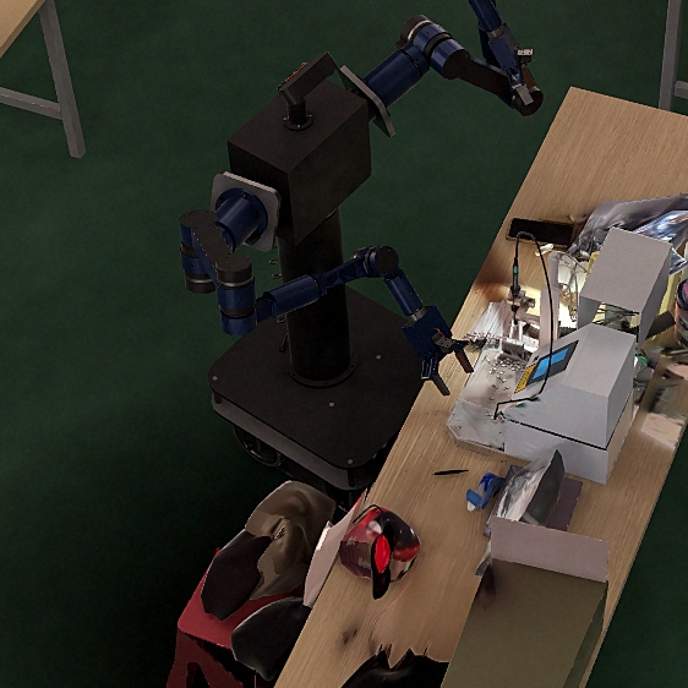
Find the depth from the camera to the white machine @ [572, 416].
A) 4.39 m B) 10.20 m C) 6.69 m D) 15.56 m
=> A
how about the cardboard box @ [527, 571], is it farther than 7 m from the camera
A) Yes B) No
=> B
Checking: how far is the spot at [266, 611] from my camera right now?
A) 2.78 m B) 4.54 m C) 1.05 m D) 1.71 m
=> B
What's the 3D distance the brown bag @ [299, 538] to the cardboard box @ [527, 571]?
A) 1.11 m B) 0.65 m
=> B
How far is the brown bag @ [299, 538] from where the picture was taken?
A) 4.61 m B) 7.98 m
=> A
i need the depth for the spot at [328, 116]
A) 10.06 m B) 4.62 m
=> B
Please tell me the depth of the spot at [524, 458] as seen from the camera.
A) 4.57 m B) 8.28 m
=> A
